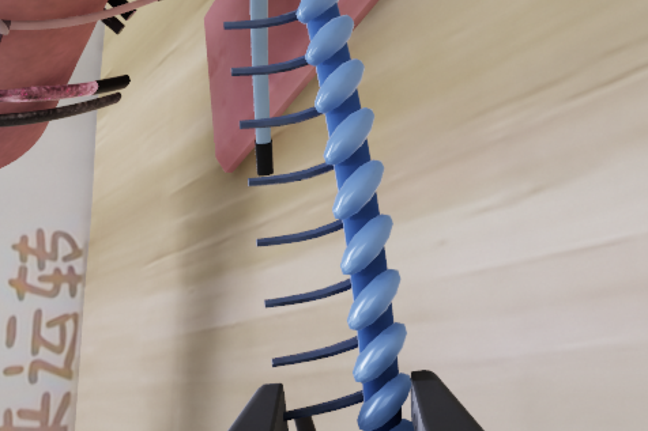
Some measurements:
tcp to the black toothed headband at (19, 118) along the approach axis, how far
Looks like 27.2 cm.
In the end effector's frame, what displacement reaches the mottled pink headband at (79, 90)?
Shift 11.4 cm left, 6.1 cm down and 28.1 cm forward.
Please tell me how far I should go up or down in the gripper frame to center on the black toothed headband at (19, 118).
The up/down move of the end effector in its own frame that lines it up with the black toothed headband at (19, 118) is 7.0 cm down.
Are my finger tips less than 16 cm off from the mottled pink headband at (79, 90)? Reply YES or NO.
NO.
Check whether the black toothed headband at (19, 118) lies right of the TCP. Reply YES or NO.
NO.
